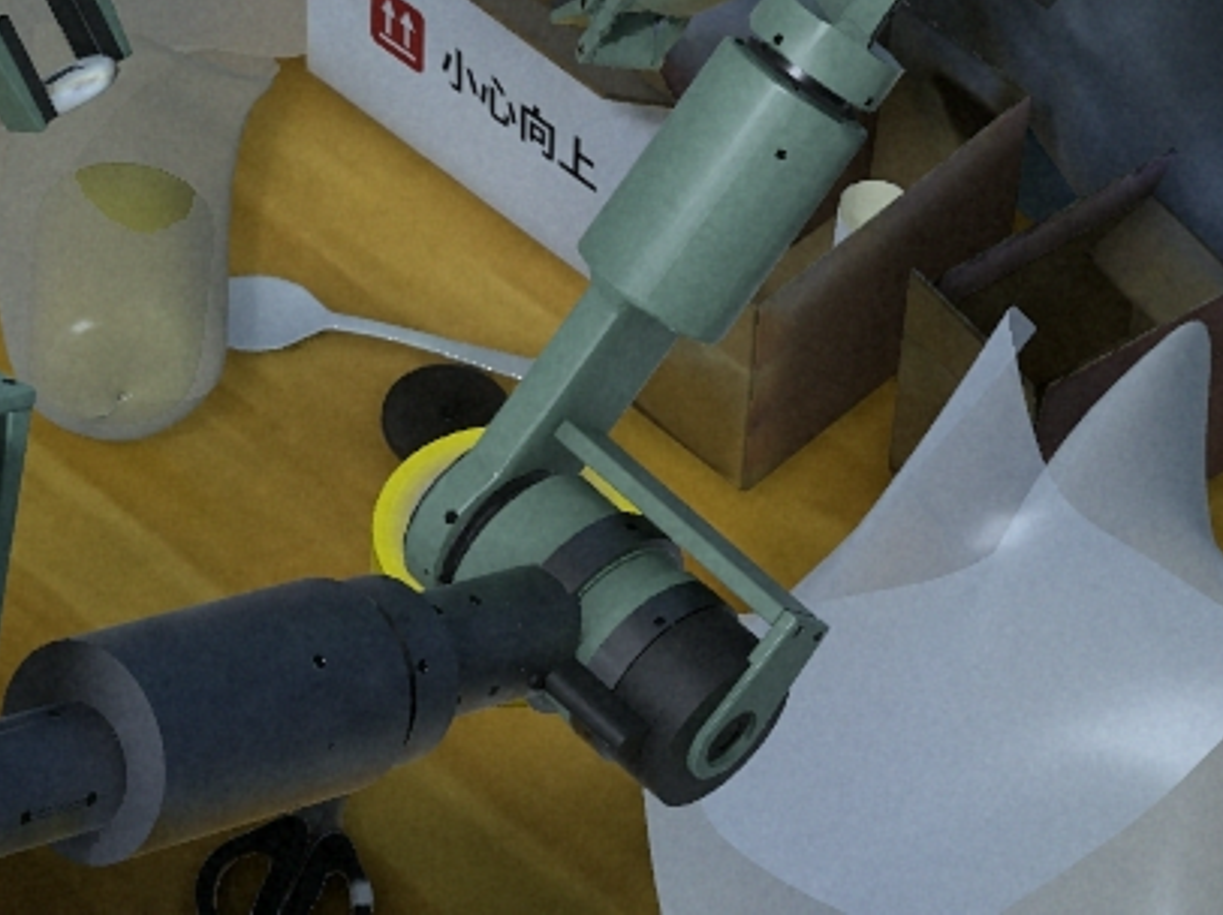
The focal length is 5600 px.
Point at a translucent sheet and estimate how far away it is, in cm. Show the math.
Location: (992, 630)
Opposite edges: (780, 878), (1107, 533)
Span in the image = sqrt((1107 - 780)^2 + (878 - 533)^2) = 475 px
True span: about 18.5 cm
Distance = focal length * true span / span in the image = 5600 * 18.5 / 475 = 218.1 cm
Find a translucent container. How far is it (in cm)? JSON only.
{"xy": [146, 341], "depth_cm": 234.3}
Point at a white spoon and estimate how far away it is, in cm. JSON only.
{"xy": [251, 326], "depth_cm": 243.2}
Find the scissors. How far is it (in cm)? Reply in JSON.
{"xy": [323, 817], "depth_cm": 225.4}
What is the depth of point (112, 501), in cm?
236.7
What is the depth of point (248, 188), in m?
2.49
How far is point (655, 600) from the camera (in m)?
1.94
